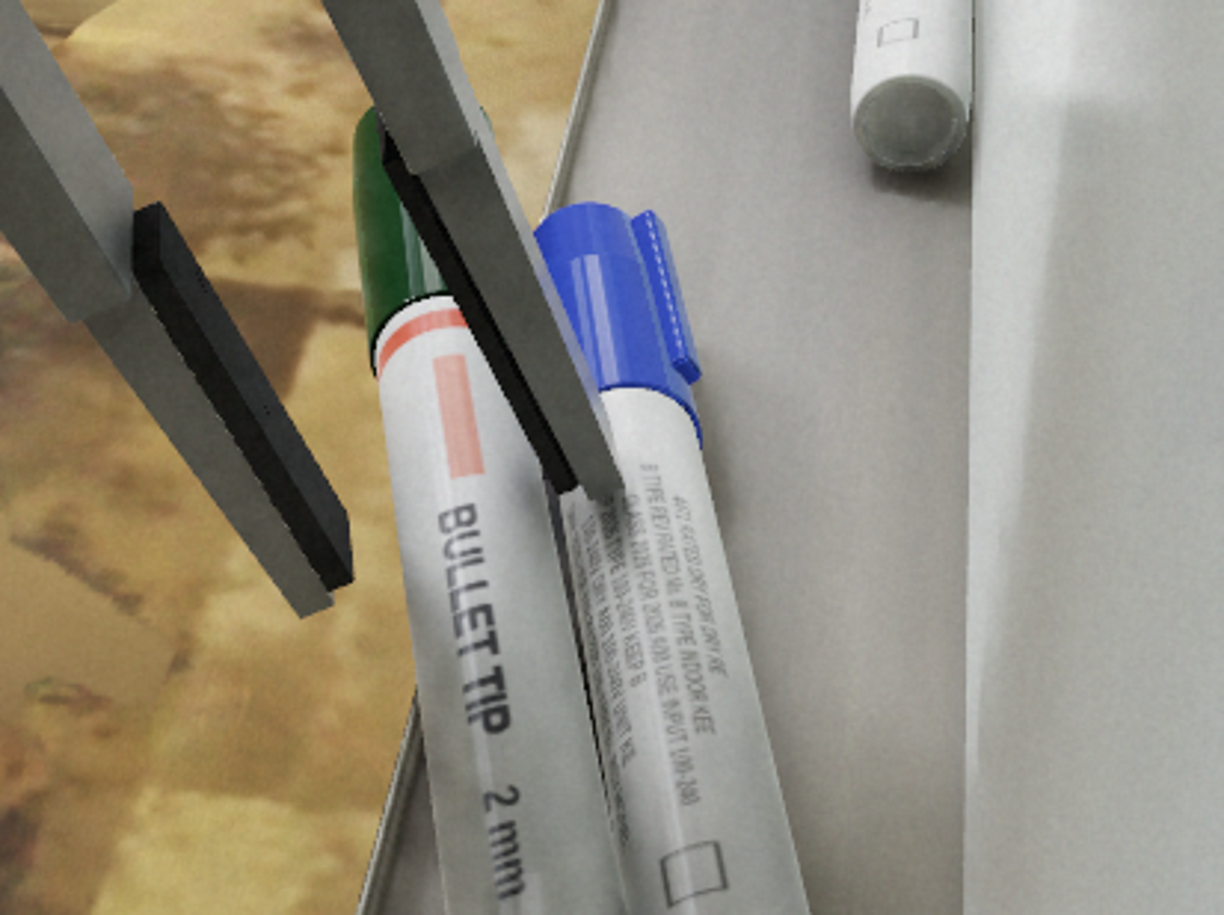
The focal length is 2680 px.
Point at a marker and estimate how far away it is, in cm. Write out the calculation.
Position in the image: (890, 63)
Opposite edges: (854, 69), (972, 69)
Apparent span = 972 − 854 = 118 px
Real span ≈ 1.6 cm
Distance = focal length × real span / apparent span = 2680 × 1.6 / 118 = 36.3 cm
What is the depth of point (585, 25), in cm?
218.0
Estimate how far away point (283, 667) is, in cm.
153.0
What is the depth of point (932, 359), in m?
0.33
